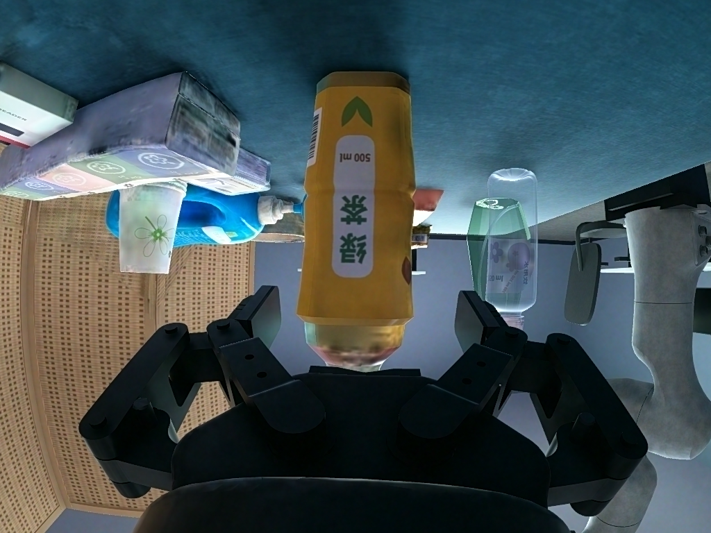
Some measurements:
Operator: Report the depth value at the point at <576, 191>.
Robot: About 0.359 m
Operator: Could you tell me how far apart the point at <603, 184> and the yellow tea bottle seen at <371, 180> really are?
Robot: About 0.338 m
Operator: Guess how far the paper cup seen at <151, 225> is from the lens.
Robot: About 0.268 m
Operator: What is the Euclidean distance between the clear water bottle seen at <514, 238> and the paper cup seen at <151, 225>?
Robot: About 0.351 m
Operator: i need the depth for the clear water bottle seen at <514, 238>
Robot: About 0.302 m
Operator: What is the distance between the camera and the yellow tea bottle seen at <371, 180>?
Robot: About 0.159 m
